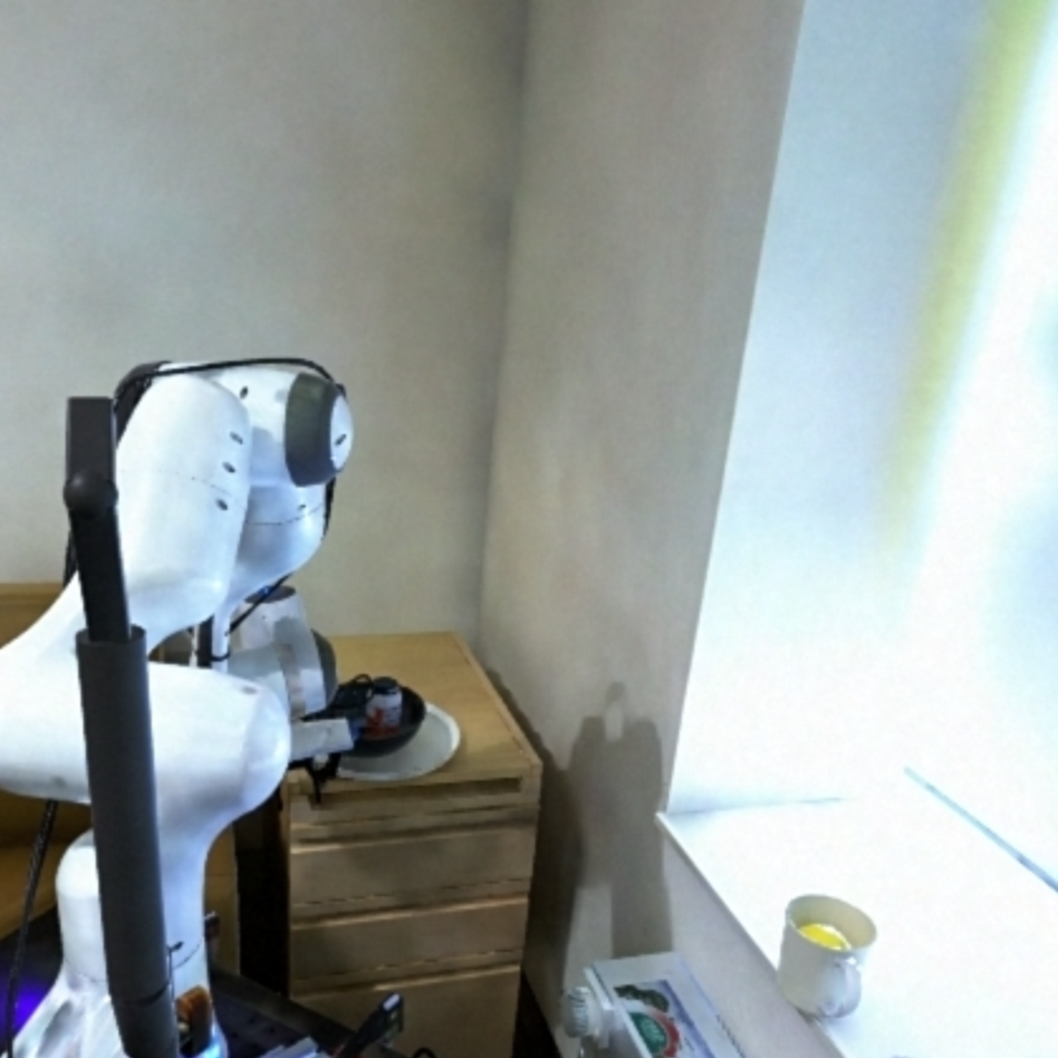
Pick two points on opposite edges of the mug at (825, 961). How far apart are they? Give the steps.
Real span ≈ 12.4 cm
Edge pixels: (818, 1017), (835, 896)
Apparent span = √((835 - 818)² + (1017 - 896)²) = 122 px
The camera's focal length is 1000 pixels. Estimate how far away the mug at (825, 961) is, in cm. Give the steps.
Depth = focal length · real span / apparent span = 1000 · 12.4 / 122 = 101.6 cm
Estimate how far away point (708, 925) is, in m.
1.273
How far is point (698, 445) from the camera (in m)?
1.261
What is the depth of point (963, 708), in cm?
133.5
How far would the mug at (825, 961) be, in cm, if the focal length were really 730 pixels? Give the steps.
Depth = focal length · real span / apparent span = 730 · 12.4 / 122 = 74.2 cm
